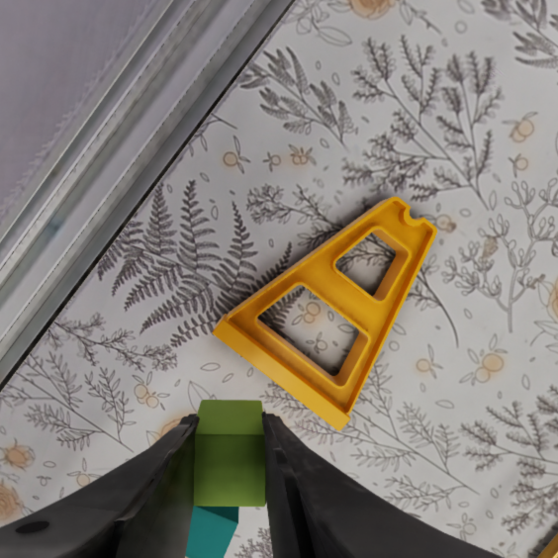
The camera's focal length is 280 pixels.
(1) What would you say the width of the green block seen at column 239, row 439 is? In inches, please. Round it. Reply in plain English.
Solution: The true width of the green block seen at column 239, row 439 is 1 in.
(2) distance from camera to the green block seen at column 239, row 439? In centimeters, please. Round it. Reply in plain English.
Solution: From where the picture was taken, the green block seen at column 239, row 439 is about 9 cm away.
